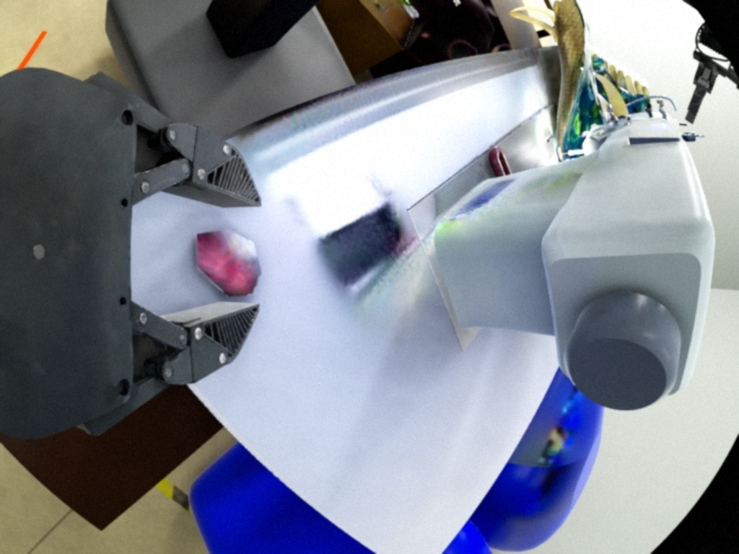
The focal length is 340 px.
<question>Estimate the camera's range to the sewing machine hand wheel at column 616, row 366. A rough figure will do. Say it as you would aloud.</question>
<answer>fifteen centimetres</answer>
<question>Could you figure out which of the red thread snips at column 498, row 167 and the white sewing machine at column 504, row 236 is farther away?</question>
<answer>the red thread snips</answer>
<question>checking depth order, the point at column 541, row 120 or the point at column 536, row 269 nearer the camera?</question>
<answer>the point at column 536, row 269</answer>
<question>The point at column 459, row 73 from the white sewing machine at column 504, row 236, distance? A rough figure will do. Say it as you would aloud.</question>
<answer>twenty-two centimetres</answer>
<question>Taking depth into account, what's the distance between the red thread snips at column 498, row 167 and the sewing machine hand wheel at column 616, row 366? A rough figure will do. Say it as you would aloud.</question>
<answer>twenty-nine centimetres</answer>
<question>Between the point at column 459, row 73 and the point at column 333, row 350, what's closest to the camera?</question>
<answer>the point at column 333, row 350</answer>
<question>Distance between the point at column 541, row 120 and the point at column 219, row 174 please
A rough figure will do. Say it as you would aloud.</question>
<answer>fifty-seven centimetres</answer>
